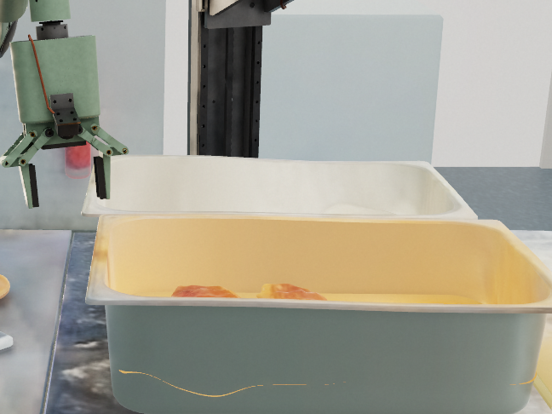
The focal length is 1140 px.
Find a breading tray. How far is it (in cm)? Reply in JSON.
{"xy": [385, 353], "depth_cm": 123.4}
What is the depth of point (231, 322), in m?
1.22
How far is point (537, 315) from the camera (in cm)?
122.5
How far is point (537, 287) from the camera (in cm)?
129.4
